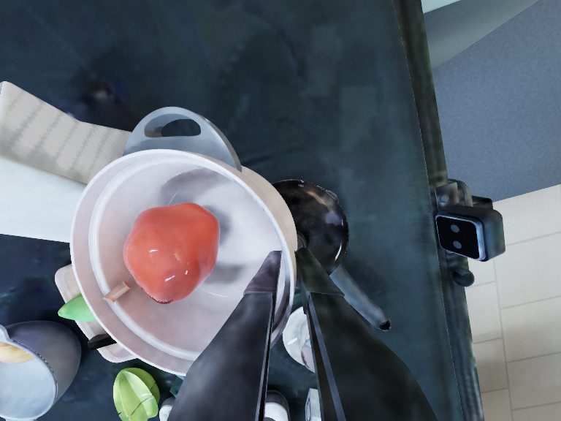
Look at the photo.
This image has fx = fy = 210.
Question: How much further away from here is the surface at (550, 324) than the black handled utensil located at (101, 338)? Tell me briefly.
Answer: Close to 81.8 cm.

Question: How much further away from here is the surface at (104, 69) than the surface at (4, 90)? Tell me briefly.
Answer: Close to 9.3 cm.

Question: How much further away from here is the surface at (507, 291) than the surface at (77, 220)? Tell me briefly.
Answer: Close to 95.5 cm.

Question: how far away is the black handled utensil located at (101, 338) from the surface at (104, 69)
Tell me briefly.
Answer: Around 31.6 cm.

Question: How far off is the surface at (305, 259) from whoever took this picture? Tell me briefly.
Answer: Roughly 9.7 cm from the viewpoint.

Question: Tell me if the surface at (158, 362) is beyond 23 cm from the camera. Yes or no?
Answer: no

Question: Please estimate how far the surface at (305, 259) lies from the surface at (158, 362). Answer in a sentence.
Answer: They're about 9.8 cm apart.

